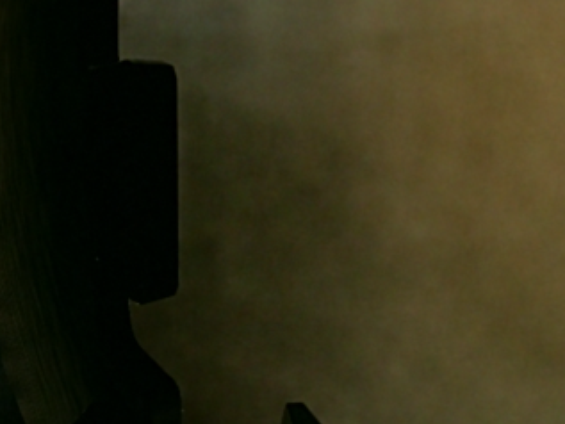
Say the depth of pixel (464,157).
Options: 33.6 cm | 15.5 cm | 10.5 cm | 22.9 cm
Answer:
15.5 cm
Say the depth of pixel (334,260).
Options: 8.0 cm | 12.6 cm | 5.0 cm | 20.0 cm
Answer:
20.0 cm
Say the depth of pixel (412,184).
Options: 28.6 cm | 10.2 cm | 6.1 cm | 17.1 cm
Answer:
17.1 cm
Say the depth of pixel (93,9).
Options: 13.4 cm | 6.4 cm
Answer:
6.4 cm
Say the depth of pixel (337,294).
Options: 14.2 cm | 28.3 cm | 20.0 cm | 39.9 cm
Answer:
20.0 cm
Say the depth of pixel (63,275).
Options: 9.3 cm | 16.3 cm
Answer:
9.3 cm
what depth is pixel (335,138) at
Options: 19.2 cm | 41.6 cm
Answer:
19.2 cm
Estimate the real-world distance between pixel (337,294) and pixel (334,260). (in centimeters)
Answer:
1.7 cm
